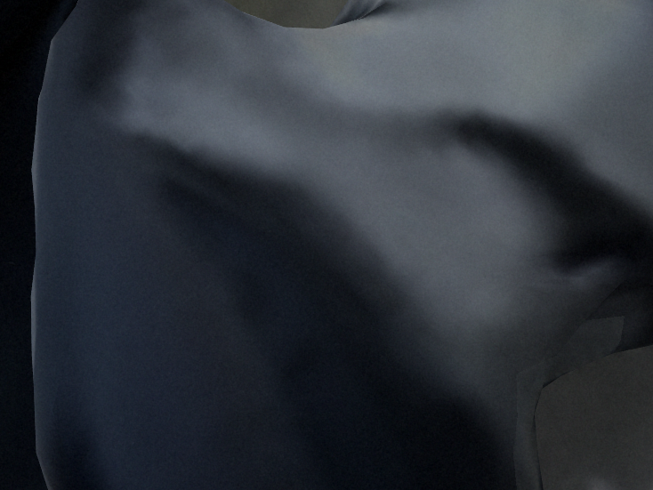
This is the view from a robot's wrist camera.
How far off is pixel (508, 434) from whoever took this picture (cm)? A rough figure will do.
10 centimeters.

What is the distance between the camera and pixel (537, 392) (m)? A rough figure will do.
0.11 meters.

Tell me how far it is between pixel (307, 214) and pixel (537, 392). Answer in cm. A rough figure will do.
4 centimeters.

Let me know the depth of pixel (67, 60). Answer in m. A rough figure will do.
0.09 meters.

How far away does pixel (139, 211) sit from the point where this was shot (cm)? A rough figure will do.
8 centimeters.

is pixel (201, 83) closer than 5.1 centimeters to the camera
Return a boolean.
False

